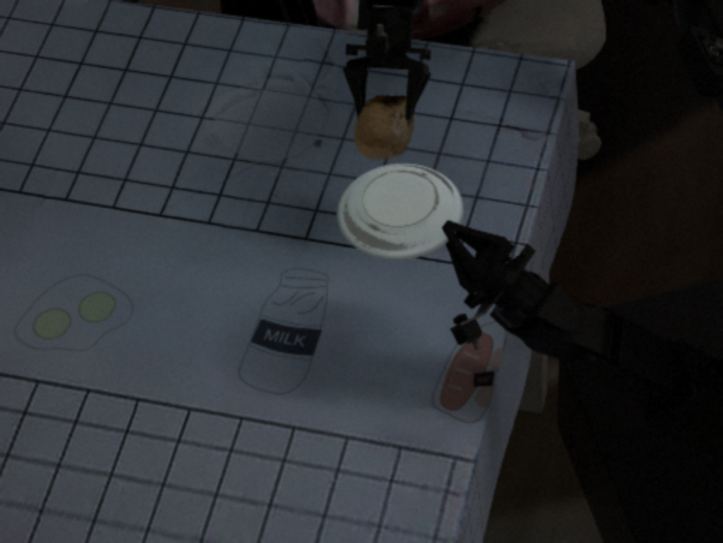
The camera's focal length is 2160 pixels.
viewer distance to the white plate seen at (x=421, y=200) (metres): 2.66
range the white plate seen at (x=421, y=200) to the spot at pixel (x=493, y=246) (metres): 0.11
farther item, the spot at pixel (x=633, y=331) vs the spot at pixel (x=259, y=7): spot at pixel (x=259, y=7)
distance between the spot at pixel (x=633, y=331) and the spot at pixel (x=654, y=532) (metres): 0.61
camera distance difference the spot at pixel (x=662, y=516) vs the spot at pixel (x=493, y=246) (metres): 0.59
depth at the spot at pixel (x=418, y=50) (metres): 2.73
